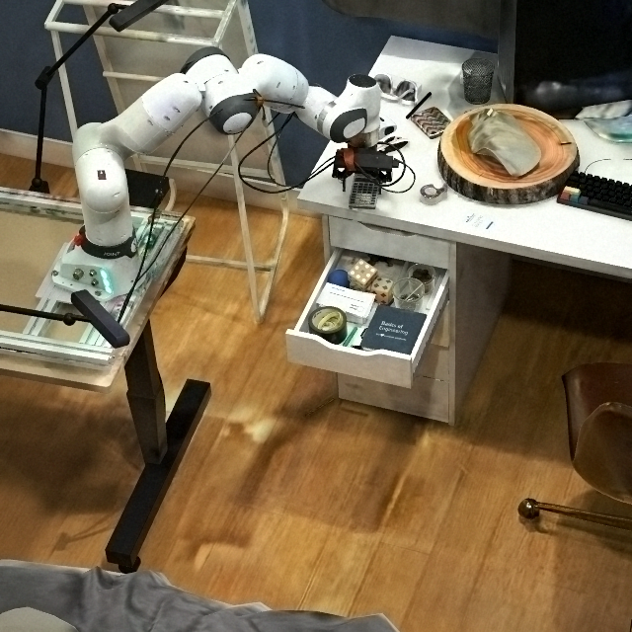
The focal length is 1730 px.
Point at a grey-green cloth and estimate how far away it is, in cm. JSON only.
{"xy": [513, 144], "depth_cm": 433.5}
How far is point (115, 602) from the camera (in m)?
3.45
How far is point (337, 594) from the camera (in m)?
4.42
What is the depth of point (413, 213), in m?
4.34
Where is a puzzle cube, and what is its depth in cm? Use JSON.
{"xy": [361, 269], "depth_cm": 443.6}
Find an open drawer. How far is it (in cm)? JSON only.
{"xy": [306, 355], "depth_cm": 430.7}
